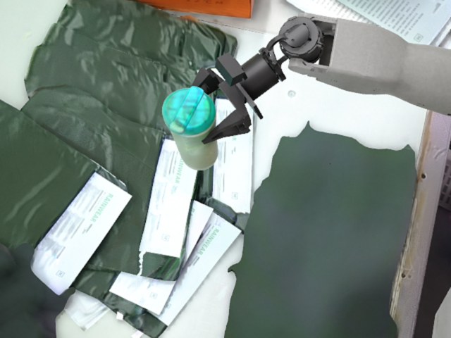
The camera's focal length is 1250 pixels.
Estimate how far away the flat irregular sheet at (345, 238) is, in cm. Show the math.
Actual size ≈ 27.6 cm
Opposite edges: (245, 226), (403, 246)
Size in the image = √((403 − 245)² + (246 − 226)²) = 159 px
Depth = focal length × actual size / size in the image = 1250 × 27.6 / 159 = 217.0 cm
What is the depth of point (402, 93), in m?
2.005
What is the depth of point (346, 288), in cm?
215.3
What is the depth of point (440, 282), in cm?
303.7
